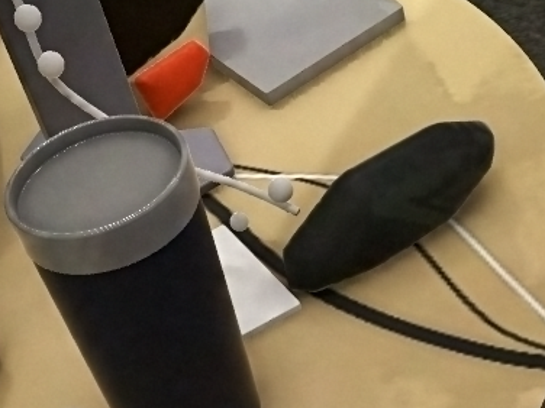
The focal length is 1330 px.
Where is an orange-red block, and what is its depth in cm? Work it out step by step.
Pixel: (174, 78)
Edges: (144, 101), (208, 58)
Size in pixels = √((208 - 144)² + (101 - 58)²) = 77 px
Physical size ≈ 5.5 cm
Depth = focal length · physical size / size in pixels = 1330 · 5.5 / 77 = 95.0 cm
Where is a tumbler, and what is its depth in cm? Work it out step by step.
Pixel: (116, 172)
Edges: (69, 332), (218, 258)
Size in pixels = √((218 - 69)² + (332 - 258)²) = 166 px
Physical size ≈ 8.1 cm
Depth = focal length · physical size / size in pixels = 1330 · 8.1 / 166 = 64.9 cm
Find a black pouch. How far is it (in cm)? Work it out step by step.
Pixel: (392, 190)
Edges: (284, 264), (494, 139)
Size in pixels = √((494 - 284)² + (264 - 139)²) = 244 px
Physical size ≈ 14.6 cm
Depth = focal length · physical size / size in pixels = 1330 · 14.6 / 244 = 79.6 cm
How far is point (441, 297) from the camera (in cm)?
76.6
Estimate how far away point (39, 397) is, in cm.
78.2
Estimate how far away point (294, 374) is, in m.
0.748
